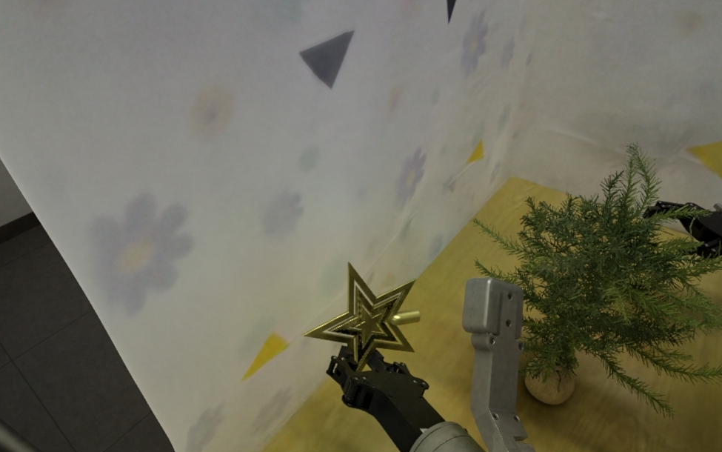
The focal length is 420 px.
which is deeper the gold star ornament located at (358, 320) or the spot at pixel (423, 316)
the spot at pixel (423, 316)
For the spot at pixel (428, 326) and the spot at pixel (505, 370), how much farther from the camera is the first, in inches?
18.1 inches
How far does the spot at pixel (503, 270) lie from the point of view of this shot, in inches?
33.9 inches
How far off is the spot at pixel (624, 267) from whoever took this picture, in inches?
17.4 inches
Can you tell me whether the spot at pixel (352, 375) or the spot at pixel (329, 418) is closer to the camera?
the spot at pixel (352, 375)
